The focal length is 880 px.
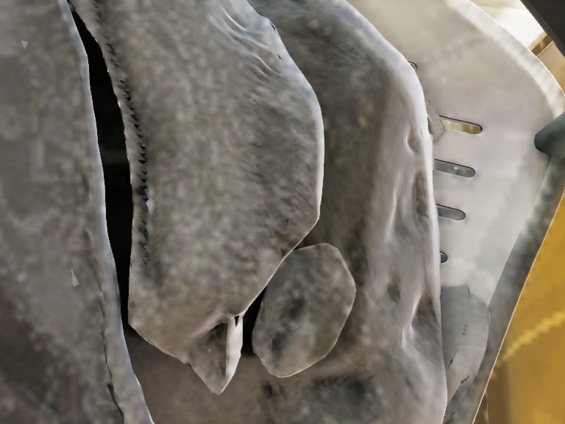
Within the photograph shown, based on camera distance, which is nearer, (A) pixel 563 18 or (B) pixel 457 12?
(A) pixel 563 18

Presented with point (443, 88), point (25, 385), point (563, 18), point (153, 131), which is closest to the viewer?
point (25, 385)

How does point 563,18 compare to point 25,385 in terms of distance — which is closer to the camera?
point 25,385

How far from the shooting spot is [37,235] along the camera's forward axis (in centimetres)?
25.0

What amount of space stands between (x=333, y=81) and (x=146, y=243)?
13.9 centimetres

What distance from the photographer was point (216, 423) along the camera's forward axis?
0.312 meters

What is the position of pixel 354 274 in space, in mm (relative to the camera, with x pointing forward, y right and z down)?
(342, 28, 24)

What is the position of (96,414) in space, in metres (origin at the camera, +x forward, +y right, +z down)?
(0.225, -0.047, 0.051)

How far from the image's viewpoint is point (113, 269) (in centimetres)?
26.0

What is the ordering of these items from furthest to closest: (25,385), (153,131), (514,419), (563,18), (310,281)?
(514,419) > (563,18) > (310,281) > (153,131) > (25,385)

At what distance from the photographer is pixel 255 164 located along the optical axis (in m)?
0.286

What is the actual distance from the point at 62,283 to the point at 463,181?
261 millimetres

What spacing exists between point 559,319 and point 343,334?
441mm

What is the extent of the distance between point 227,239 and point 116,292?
35mm

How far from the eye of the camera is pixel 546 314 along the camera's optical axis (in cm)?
73.3

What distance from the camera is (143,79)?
28.4 cm

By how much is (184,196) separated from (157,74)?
0.047 meters

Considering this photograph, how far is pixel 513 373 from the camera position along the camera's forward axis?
78.1 centimetres

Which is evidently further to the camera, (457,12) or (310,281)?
(457,12)

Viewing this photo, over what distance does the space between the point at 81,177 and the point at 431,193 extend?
0.722 feet

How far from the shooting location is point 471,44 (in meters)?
0.473

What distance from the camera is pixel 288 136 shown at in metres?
0.297

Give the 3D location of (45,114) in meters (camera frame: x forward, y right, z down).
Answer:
(0.270, -0.072, -0.030)
